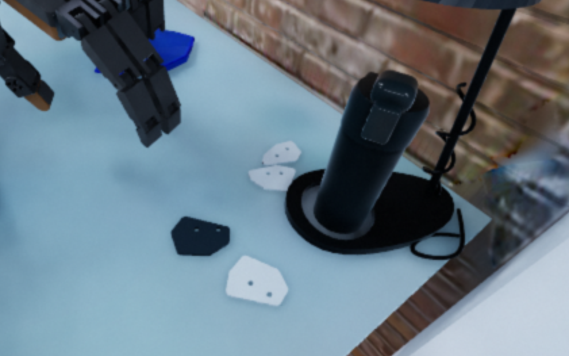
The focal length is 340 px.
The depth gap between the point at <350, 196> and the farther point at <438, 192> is 13 cm.
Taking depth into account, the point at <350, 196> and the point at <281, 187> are 13 cm apart.
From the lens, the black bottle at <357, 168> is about 37 cm away.
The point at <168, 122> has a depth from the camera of 39 cm.
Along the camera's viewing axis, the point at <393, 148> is 35 cm out.
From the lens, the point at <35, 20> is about 31 cm away.
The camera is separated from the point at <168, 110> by 39 cm.
